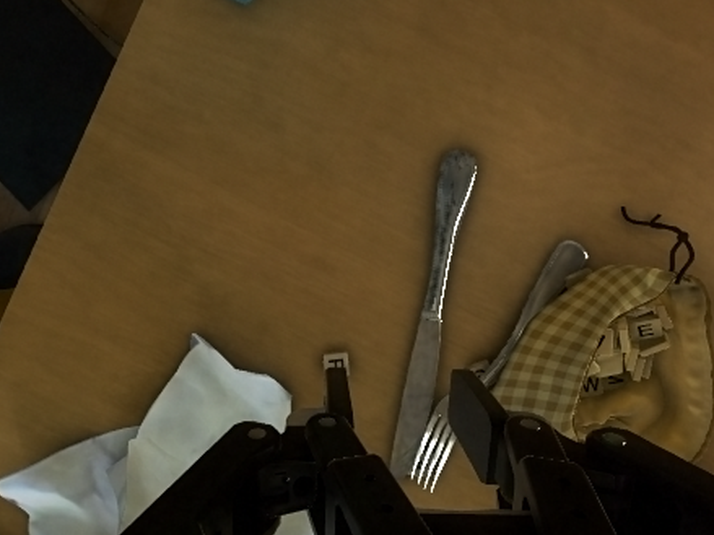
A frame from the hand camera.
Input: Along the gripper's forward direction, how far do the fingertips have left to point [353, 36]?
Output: Close to 0.199 m.
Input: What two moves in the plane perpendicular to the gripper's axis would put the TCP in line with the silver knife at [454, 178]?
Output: You'd go 0.070 m right and 0.078 m up.
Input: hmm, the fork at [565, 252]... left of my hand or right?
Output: Going by the photo, right.
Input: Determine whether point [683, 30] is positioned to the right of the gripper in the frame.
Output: yes
